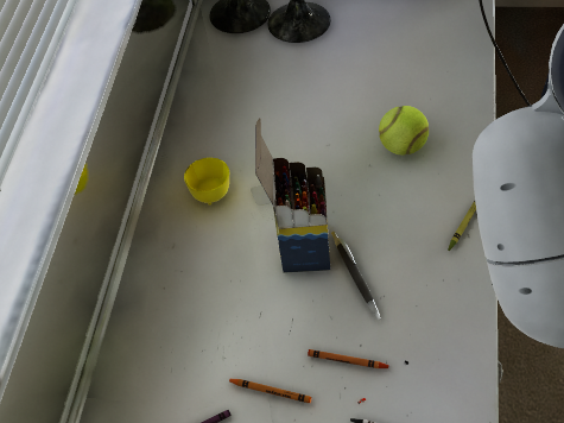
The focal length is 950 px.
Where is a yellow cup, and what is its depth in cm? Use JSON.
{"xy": [215, 181], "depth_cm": 123.3}
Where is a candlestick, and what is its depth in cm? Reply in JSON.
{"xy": [308, 24], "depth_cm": 139.8}
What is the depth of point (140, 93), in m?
1.231
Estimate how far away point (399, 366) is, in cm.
103.4
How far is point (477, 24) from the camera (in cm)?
137.5
